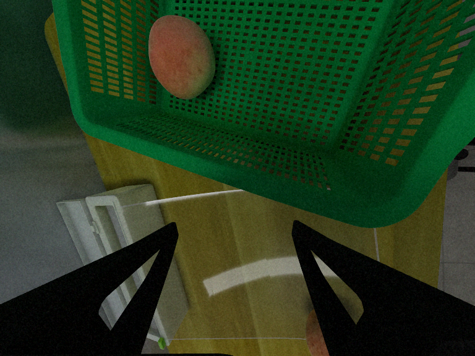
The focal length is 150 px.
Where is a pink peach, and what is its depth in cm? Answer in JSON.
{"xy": [187, 47], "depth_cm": 15.0}
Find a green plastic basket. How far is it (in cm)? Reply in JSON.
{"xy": [391, 200], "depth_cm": 10.4}
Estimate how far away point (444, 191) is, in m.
0.17
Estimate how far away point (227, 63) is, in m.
0.20
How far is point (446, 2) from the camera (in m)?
0.10
